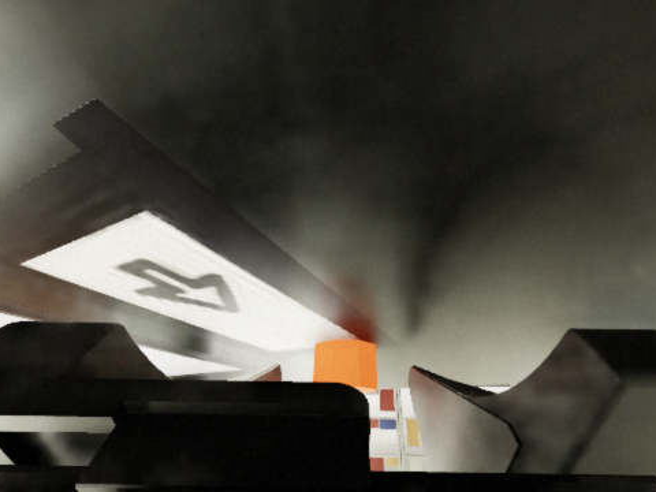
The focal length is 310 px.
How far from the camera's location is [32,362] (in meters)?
0.045

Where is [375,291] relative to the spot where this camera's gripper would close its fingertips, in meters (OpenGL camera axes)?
(0.006, 0.049, 0.059)

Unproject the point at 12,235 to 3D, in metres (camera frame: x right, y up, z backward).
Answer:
(-0.072, 0.002, -0.075)

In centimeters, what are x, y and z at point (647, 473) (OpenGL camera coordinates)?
(5.3, -3.8, -4.8)

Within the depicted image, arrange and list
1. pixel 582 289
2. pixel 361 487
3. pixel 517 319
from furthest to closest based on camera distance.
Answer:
1. pixel 517 319
2. pixel 582 289
3. pixel 361 487

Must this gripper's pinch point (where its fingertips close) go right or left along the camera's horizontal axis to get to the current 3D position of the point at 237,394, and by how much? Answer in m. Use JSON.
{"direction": "left", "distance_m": 0.020}

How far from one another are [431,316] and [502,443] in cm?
5.0

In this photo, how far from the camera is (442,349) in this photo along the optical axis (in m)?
0.155

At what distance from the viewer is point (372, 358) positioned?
142mm

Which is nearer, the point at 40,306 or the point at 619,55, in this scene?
the point at 619,55

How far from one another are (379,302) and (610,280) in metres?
0.066

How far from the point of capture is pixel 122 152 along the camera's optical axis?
51 mm

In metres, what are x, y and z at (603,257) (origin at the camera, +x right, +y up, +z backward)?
(0.068, -0.003, -0.071)

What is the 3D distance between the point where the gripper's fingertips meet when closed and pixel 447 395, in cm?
6.5

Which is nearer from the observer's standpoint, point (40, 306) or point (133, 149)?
point (133, 149)

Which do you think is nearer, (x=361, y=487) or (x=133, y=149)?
(x=361, y=487)

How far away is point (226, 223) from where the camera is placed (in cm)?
6.6

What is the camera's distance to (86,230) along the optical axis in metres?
0.071

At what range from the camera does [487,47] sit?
1.33 inches

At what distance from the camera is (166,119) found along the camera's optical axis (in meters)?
0.045

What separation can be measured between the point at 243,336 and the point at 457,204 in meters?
0.119

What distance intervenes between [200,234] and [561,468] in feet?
0.267

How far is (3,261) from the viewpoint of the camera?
3.42 inches

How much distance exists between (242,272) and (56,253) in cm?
4.5

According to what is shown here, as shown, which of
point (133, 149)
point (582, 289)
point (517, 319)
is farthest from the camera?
point (517, 319)

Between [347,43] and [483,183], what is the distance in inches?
1.29
